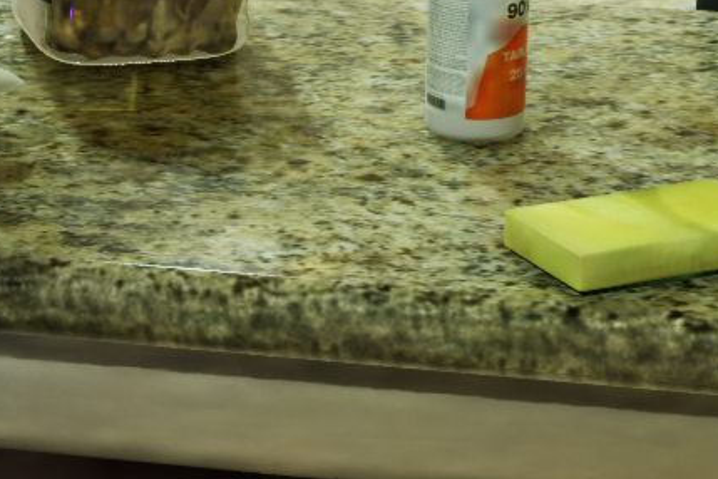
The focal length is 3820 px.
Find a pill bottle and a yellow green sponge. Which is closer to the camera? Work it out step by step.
Pill bottle: at (472, 89), depth ≈ 188.0 cm
Yellow green sponge: at (640, 252), depth ≈ 168.6 cm
Depths: 168.6 < 188.0
Answer: yellow green sponge
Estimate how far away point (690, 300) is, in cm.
168.0
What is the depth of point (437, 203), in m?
1.802
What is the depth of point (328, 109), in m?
1.941
